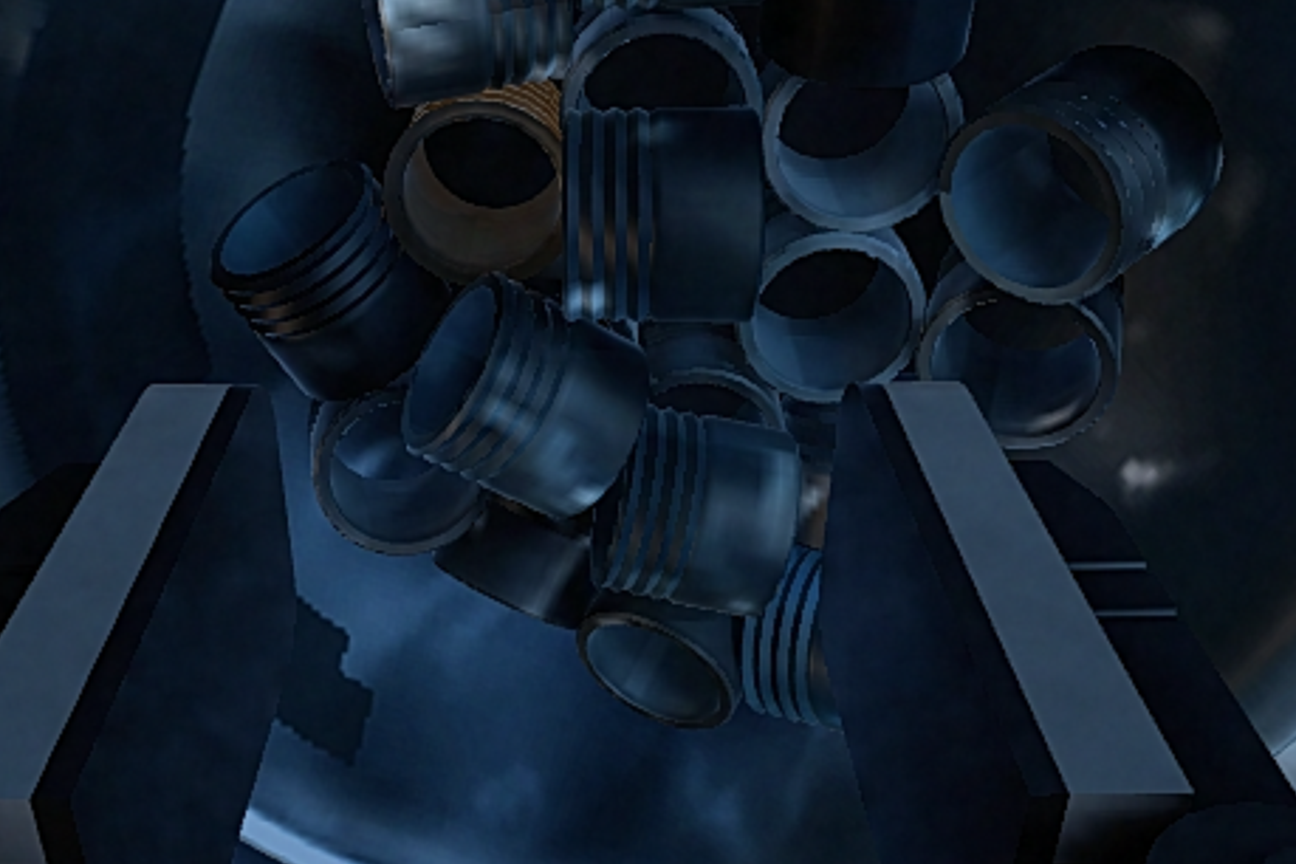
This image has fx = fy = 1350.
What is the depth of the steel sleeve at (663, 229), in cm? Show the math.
True span ≈ 2.7 cm
Opposite edges: (663, 108), (663, 321)
Apparent span = 321 − 108 = 213 px
Depth = focal length × true span / apparent span = 1350 × 2.7 / 213 = 17.1 cm
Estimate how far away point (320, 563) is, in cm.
22.8
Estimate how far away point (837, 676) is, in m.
0.090
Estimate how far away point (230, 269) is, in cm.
20.2
